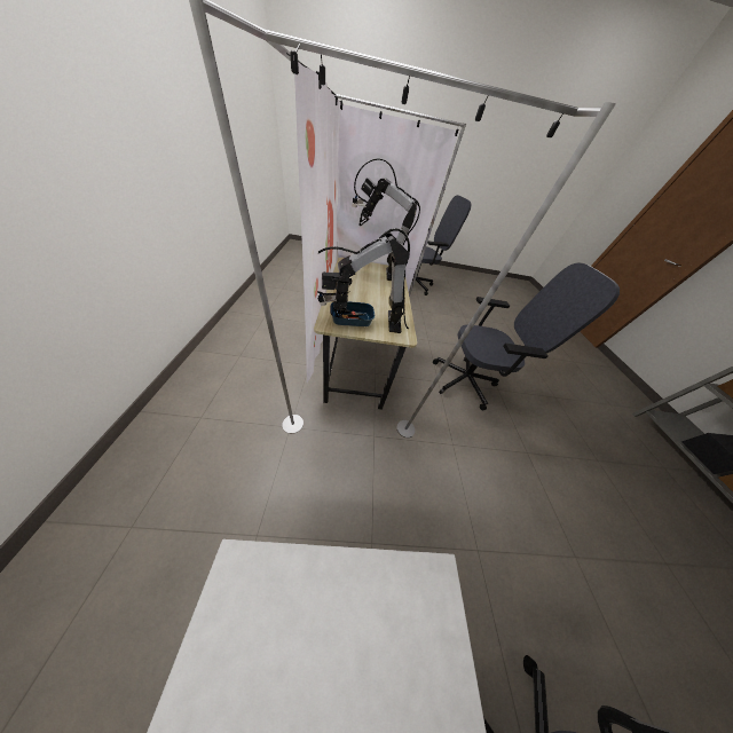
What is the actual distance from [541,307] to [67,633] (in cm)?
294.0

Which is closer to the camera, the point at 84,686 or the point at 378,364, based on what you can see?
the point at 84,686

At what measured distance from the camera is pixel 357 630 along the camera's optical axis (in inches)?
18.07

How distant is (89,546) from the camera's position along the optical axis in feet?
3.227

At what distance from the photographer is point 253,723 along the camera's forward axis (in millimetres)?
373

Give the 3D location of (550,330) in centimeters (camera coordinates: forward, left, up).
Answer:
(145.1, -125.4, 24.6)

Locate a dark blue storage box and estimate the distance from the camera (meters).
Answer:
(338,321), 1.118 meters

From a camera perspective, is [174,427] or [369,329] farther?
[174,427]

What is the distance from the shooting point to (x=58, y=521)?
1.023 metres

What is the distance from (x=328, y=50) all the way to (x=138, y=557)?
1.923 meters

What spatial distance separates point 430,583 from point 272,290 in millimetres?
2875

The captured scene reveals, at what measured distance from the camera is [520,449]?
165.1 cm

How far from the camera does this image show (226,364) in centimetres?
177.5

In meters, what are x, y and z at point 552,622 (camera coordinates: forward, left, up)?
(1.041, -0.912, -1.254)

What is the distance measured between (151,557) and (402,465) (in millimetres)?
1341

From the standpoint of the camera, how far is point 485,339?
1.733 m

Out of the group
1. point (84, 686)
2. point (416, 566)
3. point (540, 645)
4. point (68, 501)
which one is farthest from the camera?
point (68, 501)

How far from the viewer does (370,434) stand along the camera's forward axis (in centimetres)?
155.1
